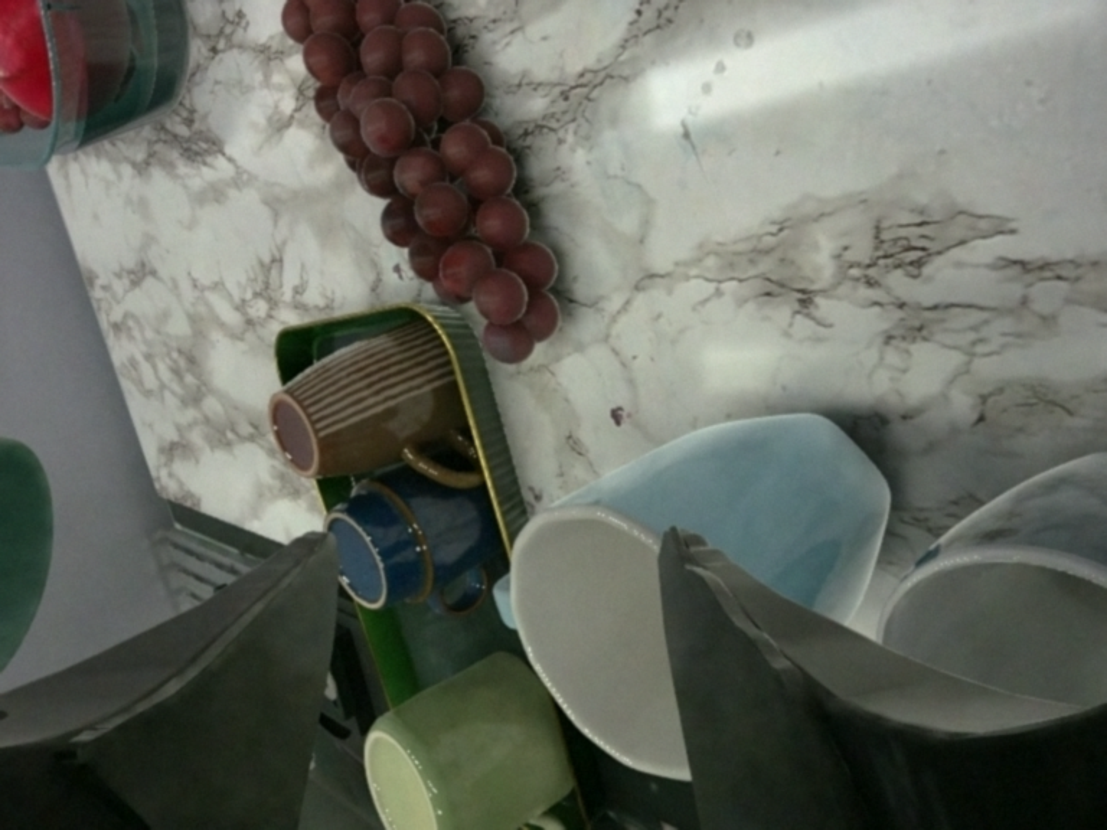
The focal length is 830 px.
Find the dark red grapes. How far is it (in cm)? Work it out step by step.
Position in the image: (401, 64)
Edges: (374, 196), (502, 132)
Size in the image = sqrt((502 - 374)**2 + (196 - 132)**2) = 143 px
True size ~ 5.9 cm
Distance = focal length * true size / size in the image = 830 * 5.9 / 143 = 34.2 cm
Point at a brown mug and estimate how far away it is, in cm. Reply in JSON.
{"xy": [358, 424], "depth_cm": 37.1}
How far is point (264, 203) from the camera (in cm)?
50.8
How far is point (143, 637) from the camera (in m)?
0.092
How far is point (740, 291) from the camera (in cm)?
29.4
